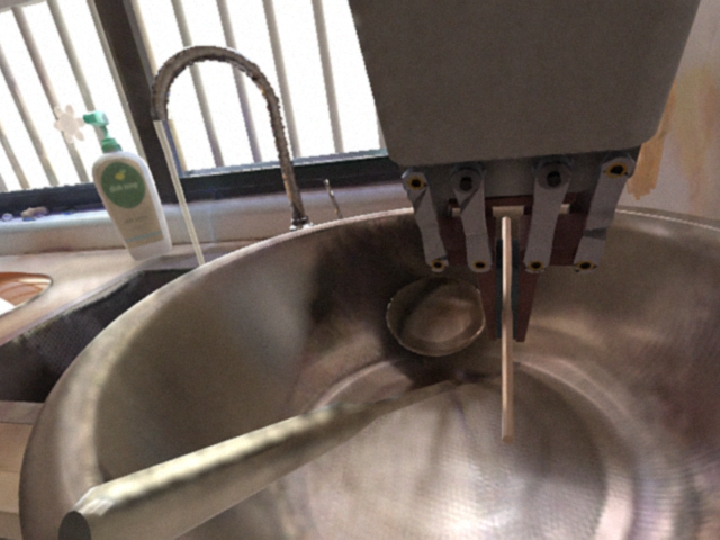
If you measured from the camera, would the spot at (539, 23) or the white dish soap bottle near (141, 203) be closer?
The spot at (539, 23).
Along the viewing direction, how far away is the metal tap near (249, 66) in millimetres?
563mm.
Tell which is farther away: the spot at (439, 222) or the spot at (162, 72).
The spot at (162, 72).
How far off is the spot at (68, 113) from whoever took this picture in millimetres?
1052mm.
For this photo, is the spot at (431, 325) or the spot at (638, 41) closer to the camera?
The spot at (638, 41).
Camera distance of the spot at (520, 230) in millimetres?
173mm.
